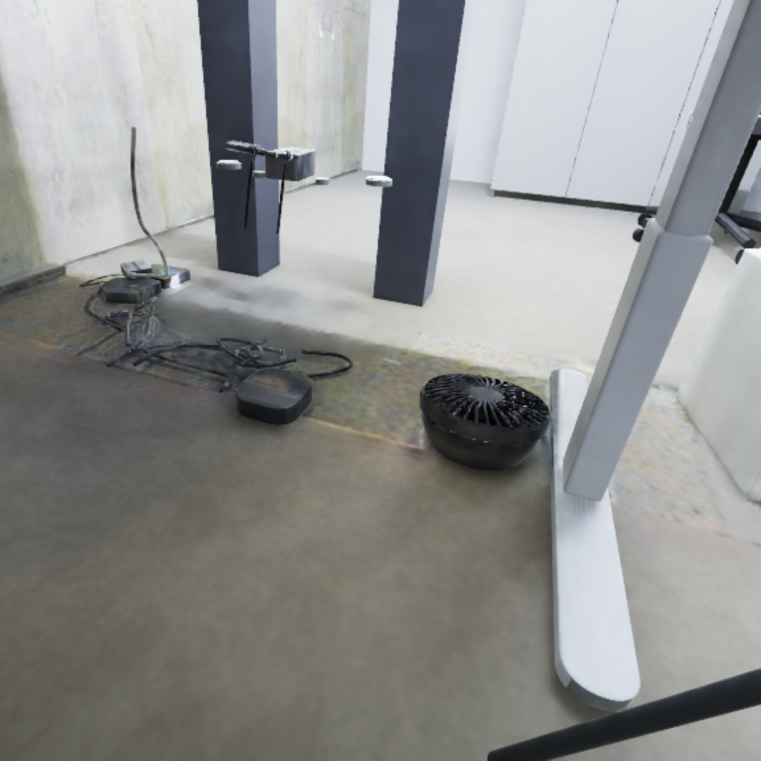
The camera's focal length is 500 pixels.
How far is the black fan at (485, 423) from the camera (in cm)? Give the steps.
True size ≈ 18.4 cm
Edges: (420, 407), (541, 437)
Size in pixels = √((541 − 420)² + (437 − 407)²) = 125 px
Depth = focal length × true size / size in pixels = 500 × 18.4 / 125 = 73.6 cm
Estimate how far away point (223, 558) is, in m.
0.61
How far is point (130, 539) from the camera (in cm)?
62.6
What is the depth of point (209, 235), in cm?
186.5
